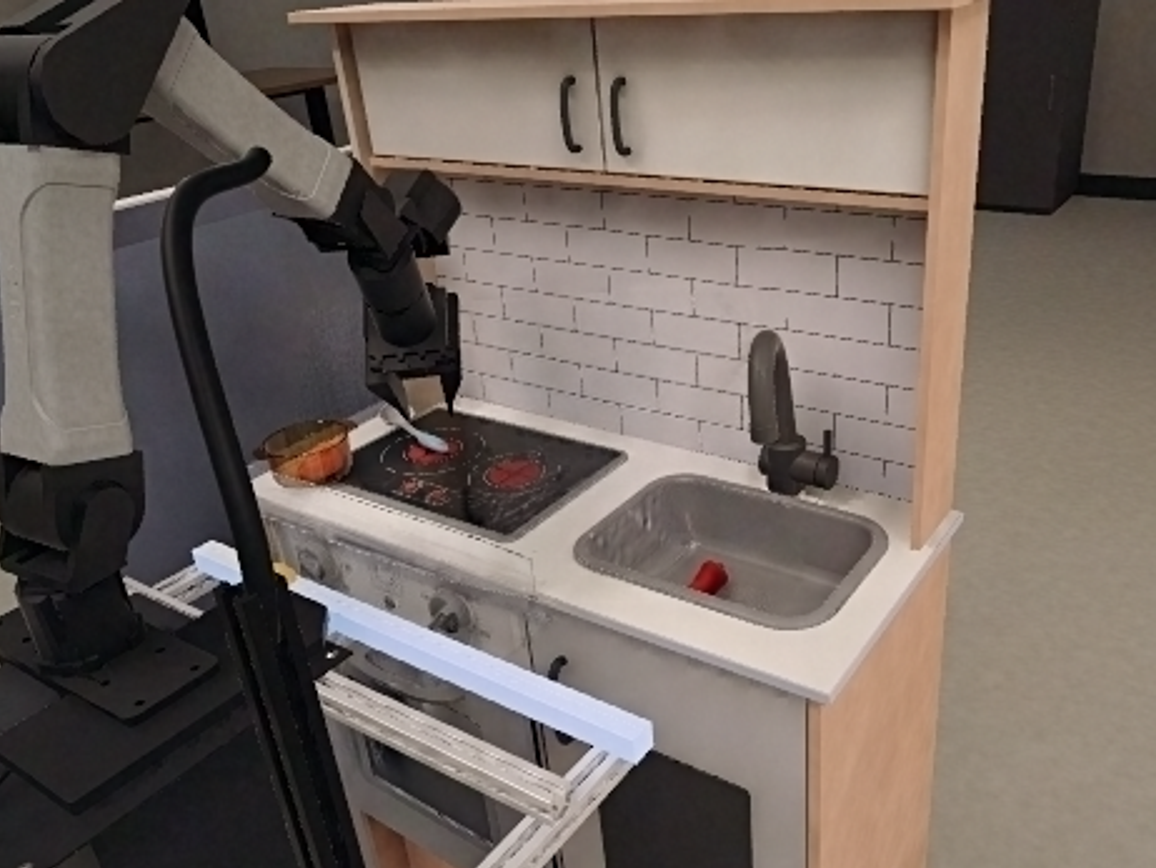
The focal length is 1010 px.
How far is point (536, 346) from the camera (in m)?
1.109
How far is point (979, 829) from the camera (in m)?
1.439
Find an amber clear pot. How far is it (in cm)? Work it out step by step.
Position in the image: (309, 469)
Endpoints: (250, 452), (350, 452)
Size in the image = 350 − 250 = 100 px
True size ≈ 9.5 cm
Depth = focal length × true size / size in the image = 1010 × 9.5 / 100 = 96.0 cm
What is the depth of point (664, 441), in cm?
106.4
